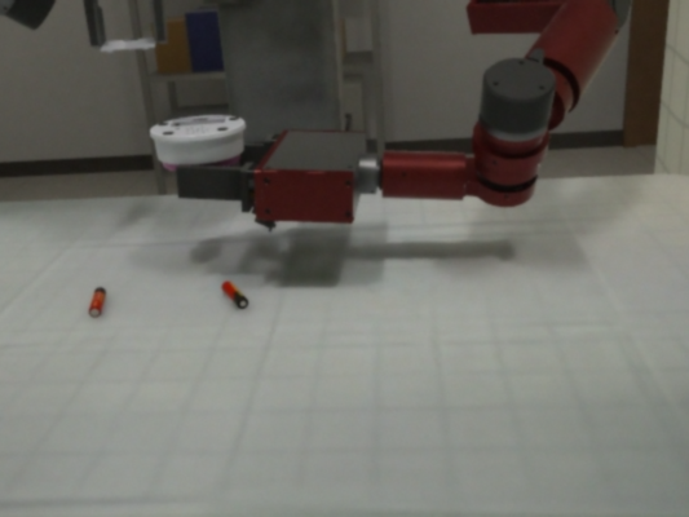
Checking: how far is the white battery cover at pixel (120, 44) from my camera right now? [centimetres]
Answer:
Depth: 73.7 cm.
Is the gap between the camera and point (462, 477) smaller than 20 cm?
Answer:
Nope
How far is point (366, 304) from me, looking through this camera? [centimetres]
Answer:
Estimated at 65.7 cm.
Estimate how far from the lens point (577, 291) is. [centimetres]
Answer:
65.5 cm.
